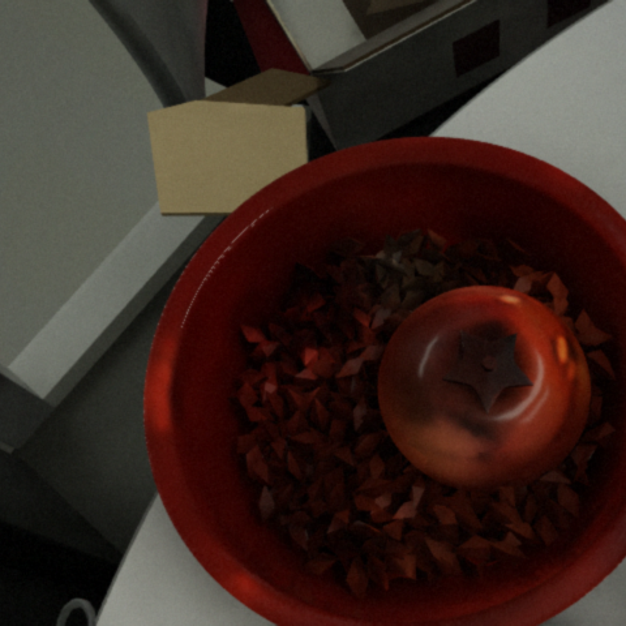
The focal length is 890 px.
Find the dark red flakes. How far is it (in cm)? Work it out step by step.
Position in the image: (325, 472)
Edge pixels: (397, 234), (454, 575)
Span in the image = sqrt((454 - 397)**2 + (575 - 234)**2) = 346 px
True span ~ 11.5 cm
Depth = focal length * true span / span in the image = 890 * 11.5 / 346 = 29.6 cm
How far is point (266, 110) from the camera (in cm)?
45.4
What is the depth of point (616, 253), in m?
0.27
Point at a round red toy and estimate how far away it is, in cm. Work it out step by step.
Position in the image: (526, 374)
Edge pixels: (378, 388), (590, 388)
Span in the image = 590 - 378 = 212 px
True span ~ 6.2 cm
Depth = focal length * true span / span in the image = 890 * 6.2 / 212 = 26.0 cm
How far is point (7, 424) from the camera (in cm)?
112.1
